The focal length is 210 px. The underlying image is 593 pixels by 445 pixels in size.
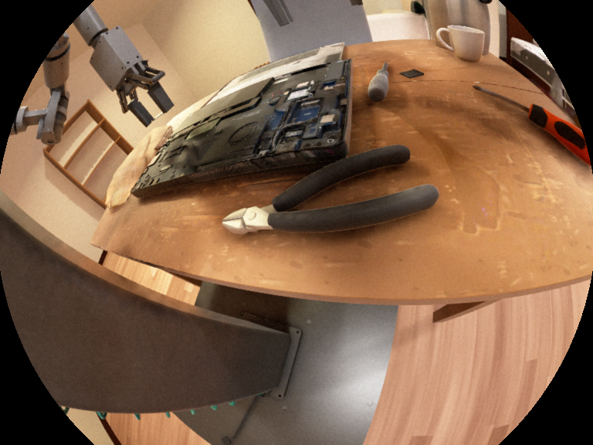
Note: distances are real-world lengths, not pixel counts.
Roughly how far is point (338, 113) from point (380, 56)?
0.268 m

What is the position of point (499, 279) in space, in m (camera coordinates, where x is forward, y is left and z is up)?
(0.069, -0.108, -0.030)

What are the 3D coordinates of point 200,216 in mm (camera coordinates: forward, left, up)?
(188, 94, 6)

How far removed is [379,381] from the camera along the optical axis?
11.87 inches

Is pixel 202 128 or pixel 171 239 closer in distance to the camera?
pixel 171 239

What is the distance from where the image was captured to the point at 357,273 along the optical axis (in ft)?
0.347

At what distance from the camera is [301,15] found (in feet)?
1.492

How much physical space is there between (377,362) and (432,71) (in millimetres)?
510

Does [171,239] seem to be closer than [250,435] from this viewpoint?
Yes

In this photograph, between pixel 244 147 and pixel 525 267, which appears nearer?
pixel 525 267

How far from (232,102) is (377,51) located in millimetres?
302

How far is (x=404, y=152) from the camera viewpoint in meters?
0.119

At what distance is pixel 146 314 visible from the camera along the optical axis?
14.0 centimetres

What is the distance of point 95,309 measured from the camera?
9.6 cm

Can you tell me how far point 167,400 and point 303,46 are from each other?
927 millimetres

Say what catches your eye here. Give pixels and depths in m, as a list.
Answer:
- orange black screwdriver (490,93): 0.124 m
- black side cutters (385,209): 0.102 m
- black laptop battery (253,92): 0.278 m
- white coffee mug (459,54): 0.179 m

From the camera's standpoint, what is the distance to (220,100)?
34.0cm

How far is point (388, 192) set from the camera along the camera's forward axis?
124 mm
